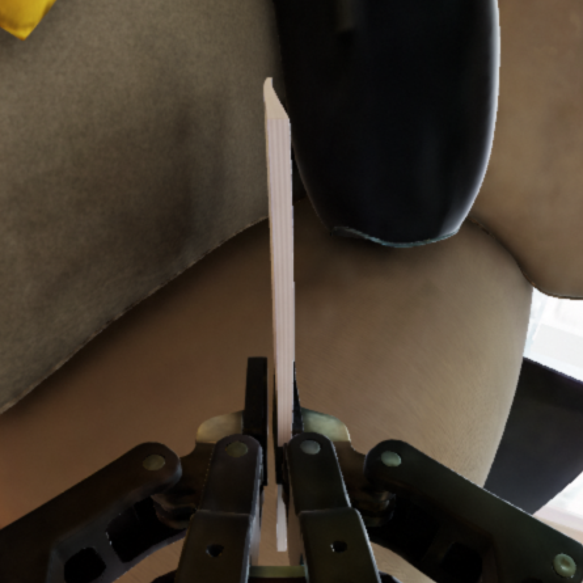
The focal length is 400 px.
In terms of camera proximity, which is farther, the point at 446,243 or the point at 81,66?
the point at 446,243

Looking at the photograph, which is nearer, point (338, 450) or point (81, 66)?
point (338, 450)

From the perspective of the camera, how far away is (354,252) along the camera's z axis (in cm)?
41.5

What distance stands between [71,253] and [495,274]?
46.4 centimetres

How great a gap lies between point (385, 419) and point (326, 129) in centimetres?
24.9

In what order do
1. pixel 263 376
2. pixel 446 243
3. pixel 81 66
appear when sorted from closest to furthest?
pixel 263 376 → pixel 81 66 → pixel 446 243

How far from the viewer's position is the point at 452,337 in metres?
0.343

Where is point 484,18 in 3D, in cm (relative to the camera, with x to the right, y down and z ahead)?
(16.1, -21.7, 24.5)

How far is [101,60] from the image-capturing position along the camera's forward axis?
0.189 metres

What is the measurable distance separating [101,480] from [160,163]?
226 millimetres

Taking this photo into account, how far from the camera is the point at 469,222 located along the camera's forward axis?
524mm

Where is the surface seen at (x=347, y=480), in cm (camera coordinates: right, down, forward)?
(1.4, 4.4, 8.6)

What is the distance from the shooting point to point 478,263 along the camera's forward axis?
1.490 ft

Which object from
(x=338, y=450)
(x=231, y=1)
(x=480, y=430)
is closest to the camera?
(x=338, y=450)

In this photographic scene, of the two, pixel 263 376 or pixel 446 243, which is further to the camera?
pixel 446 243

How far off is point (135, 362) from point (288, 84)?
0.919 ft

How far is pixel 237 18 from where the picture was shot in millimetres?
270

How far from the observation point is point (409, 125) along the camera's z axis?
0.307 m

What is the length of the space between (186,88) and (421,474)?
0.271m

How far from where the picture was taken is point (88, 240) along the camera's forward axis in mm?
221

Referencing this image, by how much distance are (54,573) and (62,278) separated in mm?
197

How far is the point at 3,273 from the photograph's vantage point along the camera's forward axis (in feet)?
0.582

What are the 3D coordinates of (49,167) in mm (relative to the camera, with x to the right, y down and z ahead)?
(-133, -68, 183)
